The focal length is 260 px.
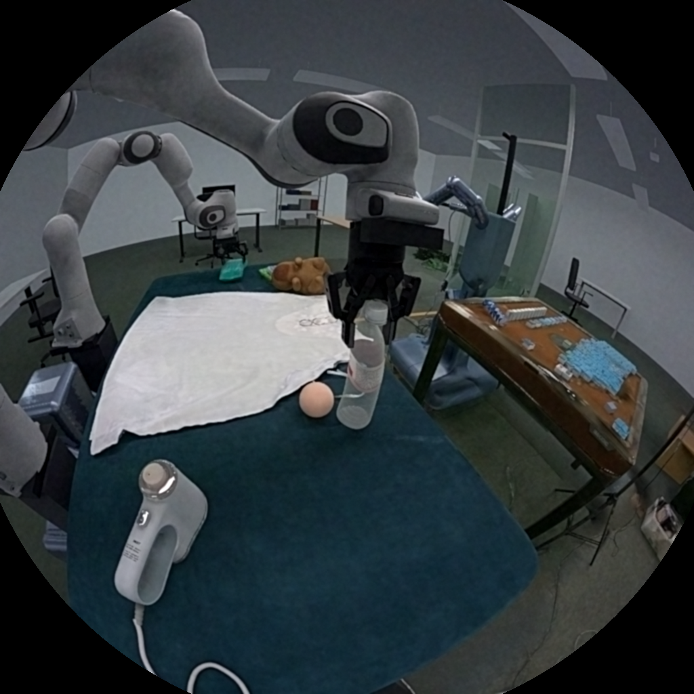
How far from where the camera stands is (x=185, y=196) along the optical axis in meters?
0.735

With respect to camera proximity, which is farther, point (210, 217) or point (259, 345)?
point (210, 217)

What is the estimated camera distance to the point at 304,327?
0.723 meters

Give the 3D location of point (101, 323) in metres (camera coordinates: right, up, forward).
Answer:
(-0.788, 0.075, 0.580)

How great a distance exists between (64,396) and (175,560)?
537mm

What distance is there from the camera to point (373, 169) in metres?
0.242

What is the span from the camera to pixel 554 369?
705 millimetres

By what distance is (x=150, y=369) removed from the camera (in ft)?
1.644

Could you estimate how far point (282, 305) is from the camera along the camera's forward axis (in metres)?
0.814

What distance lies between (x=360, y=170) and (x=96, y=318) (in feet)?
2.833

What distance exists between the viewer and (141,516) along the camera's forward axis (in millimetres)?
183

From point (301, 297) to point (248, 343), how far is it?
0.317 metres

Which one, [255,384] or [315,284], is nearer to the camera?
[255,384]

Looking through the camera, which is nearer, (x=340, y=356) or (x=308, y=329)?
(x=340, y=356)

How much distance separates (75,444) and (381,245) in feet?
2.784

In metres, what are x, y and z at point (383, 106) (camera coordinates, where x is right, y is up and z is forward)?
(0.041, 0.270, 0.205)

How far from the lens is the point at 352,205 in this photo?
27.8 centimetres
